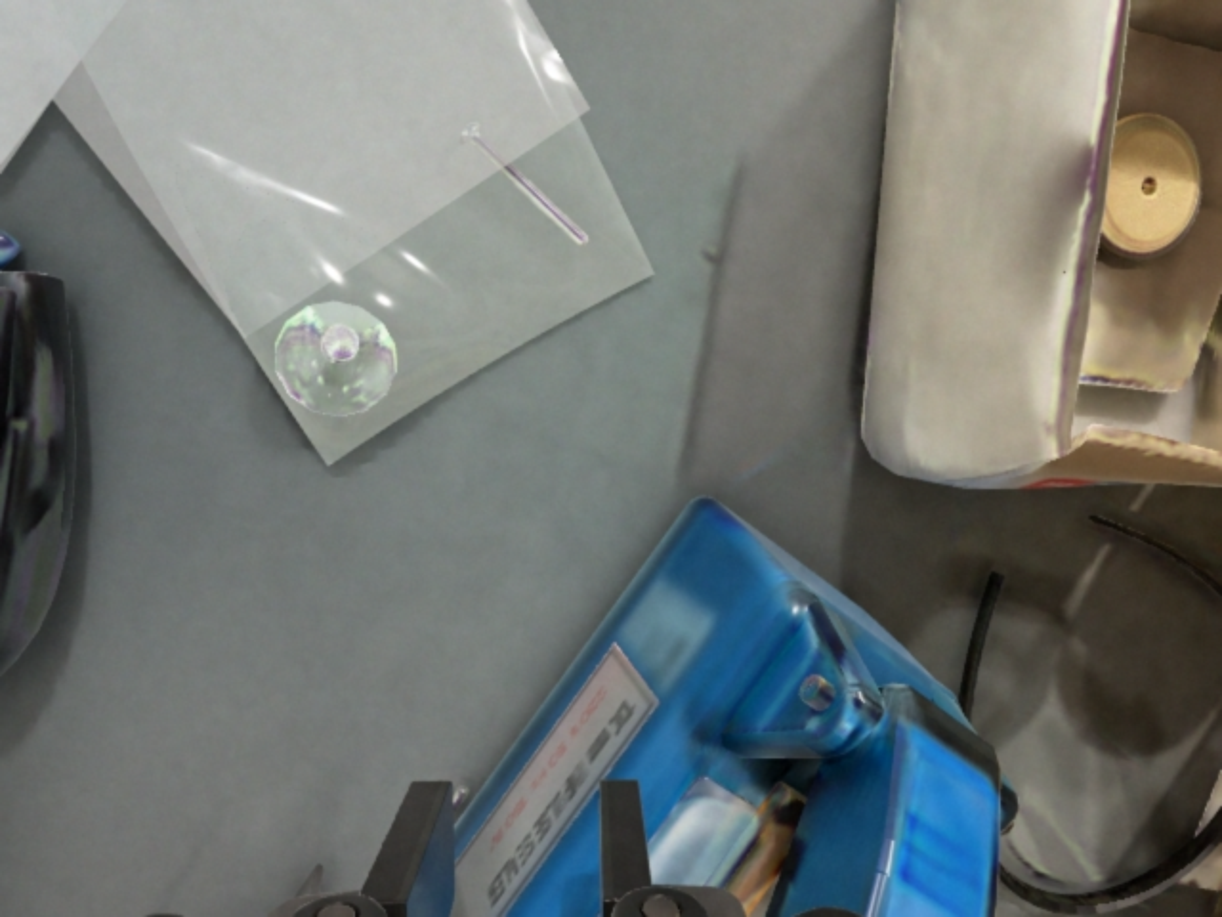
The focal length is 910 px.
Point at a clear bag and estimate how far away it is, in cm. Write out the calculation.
Position in the image: (470, 287)
Endpoints: (257, 361), (599, 160)
Span in the image = √((599 - 257)² + (361 - 160)²) = 397 px
True span ≈ 10.5 cm
Distance = focal length · true span / span in the image = 910 · 10.5 / 397 = 24.1 cm
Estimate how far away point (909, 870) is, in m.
0.160
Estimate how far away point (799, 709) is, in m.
0.187
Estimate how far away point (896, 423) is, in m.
0.253
